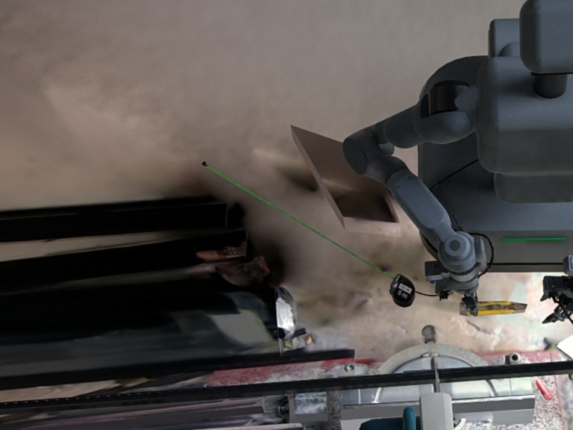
The camera sees the surface at x=456, y=93 at a depth of 8.5 ft.
The distance from the camera to the long yellow block seen at x=487, y=310 is 9.9 ft.
The picture puts the long black rail seen at x=310, y=386 at a depth of 9.8 ft.
The camera depth at the flat brownish-grey block seen at x=336, y=178 is 11.0 ft.
Measured from the camera, the surface at x=286, y=308 is 10.3 ft away.
The long thin bar seen at x=211, y=409 is at a depth of 9.9 ft.
The estimated depth of the long dark slab seen at x=229, y=369 from the camera is 10.2 ft.
The surface at x=545, y=384 sits 9.9 ft from the camera.
